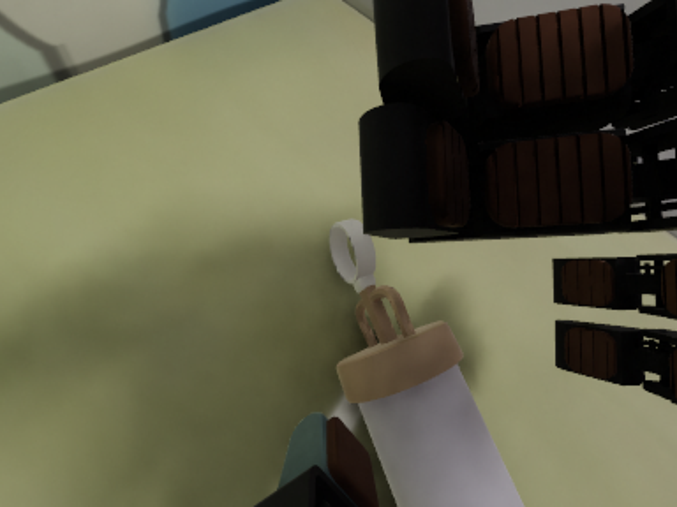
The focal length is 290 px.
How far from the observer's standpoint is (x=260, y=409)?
0.441 feet

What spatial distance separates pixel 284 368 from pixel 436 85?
13.5cm

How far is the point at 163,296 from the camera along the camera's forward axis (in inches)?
5.68

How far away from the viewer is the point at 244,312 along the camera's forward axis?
0.151m

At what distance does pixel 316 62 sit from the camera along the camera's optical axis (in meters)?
0.255

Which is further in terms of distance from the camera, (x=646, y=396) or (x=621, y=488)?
(x=646, y=396)

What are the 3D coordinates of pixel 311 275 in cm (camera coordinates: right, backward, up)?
(-1.6, -16.9, -1.3)

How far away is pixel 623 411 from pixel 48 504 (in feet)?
0.968

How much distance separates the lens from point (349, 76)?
258mm

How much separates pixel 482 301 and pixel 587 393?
3.30 inches

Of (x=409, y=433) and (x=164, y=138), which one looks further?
(x=164, y=138)

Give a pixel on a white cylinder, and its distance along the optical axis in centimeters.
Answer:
[445, 426], 10.4 centimeters

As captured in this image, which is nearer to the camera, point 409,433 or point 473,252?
point 409,433

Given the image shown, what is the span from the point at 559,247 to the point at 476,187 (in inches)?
8.83

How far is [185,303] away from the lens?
14.6 centimetres

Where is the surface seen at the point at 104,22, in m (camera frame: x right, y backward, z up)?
(-0.146, -0.182, 0.145)

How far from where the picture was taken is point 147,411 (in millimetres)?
124

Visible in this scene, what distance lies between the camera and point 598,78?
5.6 centimetres
